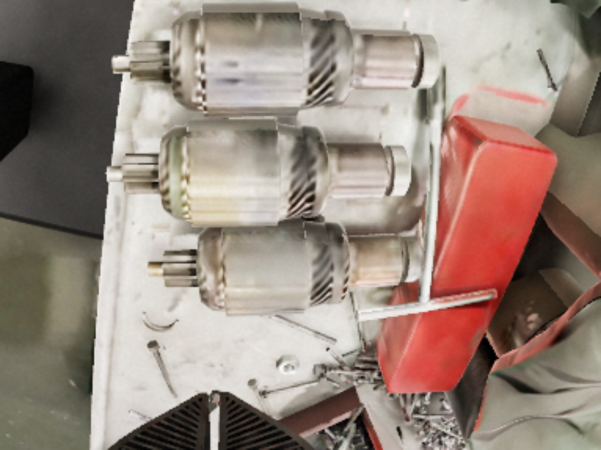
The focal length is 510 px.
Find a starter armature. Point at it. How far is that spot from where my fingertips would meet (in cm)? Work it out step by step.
Where the fingertips would meet: at (215, 428), depth: about 15.4 cm
Starter armature: at (206, 185), depth: about 24.7 cm
Ahead = object depth - fingertip depth = 24.7 - 15.4 = 9.3 cm
Right of the fingertips: about -0.6 cm
Down from the fingertips: about -7.8 cm
Straight-line distance = sqrt(ahead^2 + right^2 + down^2) = sqrt(9.3^2 + (-0.6)^2 + (-7.8)^2) = 12.2 cm
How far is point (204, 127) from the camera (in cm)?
25.6
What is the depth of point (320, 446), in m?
0.380
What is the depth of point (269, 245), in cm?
27.5
